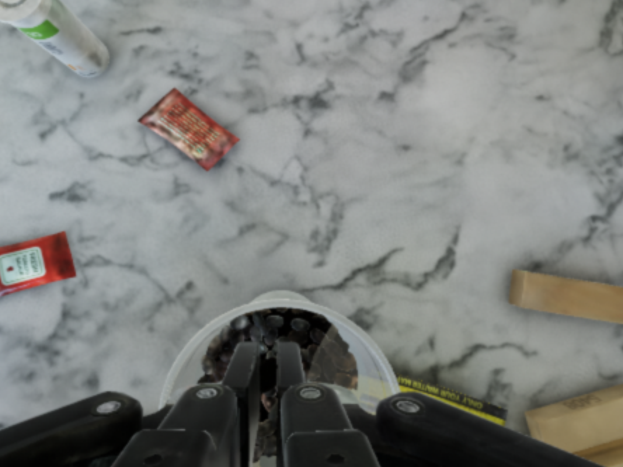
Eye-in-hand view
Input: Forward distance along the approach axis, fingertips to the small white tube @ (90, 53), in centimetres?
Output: 12.8 cm
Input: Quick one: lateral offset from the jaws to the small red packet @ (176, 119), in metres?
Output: left by 0.071 m
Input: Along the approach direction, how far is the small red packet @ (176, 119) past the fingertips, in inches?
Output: 5.7 in
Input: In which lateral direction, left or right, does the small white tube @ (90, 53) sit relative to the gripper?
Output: left
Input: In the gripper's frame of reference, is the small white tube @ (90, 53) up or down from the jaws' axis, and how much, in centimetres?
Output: up by 15.9 cm
